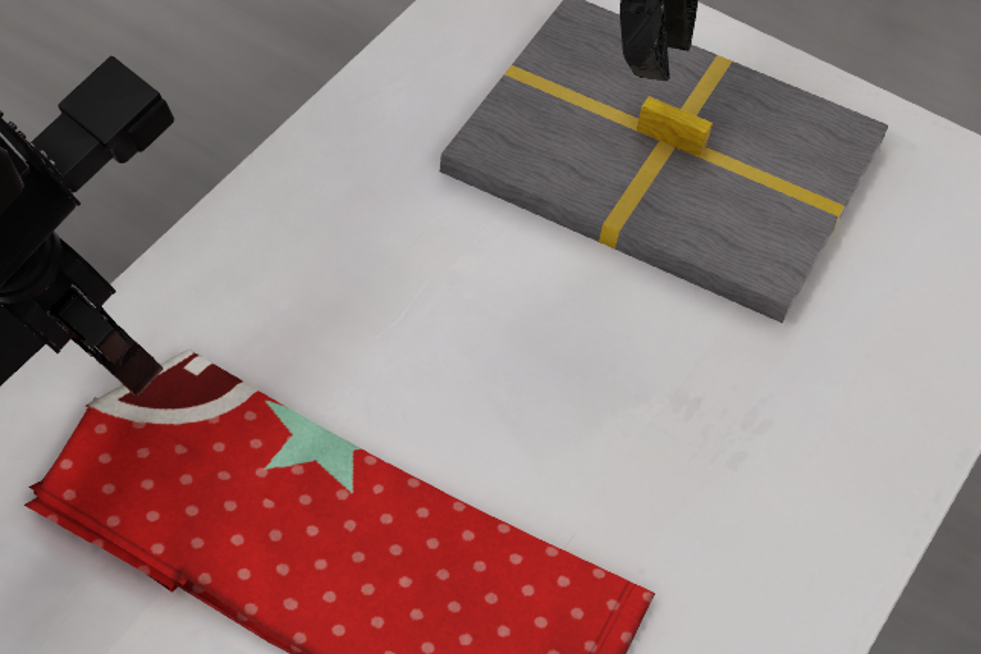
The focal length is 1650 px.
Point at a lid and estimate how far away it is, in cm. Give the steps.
Position in the image: (709, 188)
Opposite edges: (501, 76), (836, 224)
Size in the image = √((836 - 501)² + (224 - 76)²) = 366 px
Actual size ≈ 29.7 cm
Depth = focal length · actual size / size in the image = 1650 · 29.7 / 366 = 133.9 cm
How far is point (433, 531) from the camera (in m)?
1.10
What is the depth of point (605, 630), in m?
1.07
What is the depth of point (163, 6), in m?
2.51
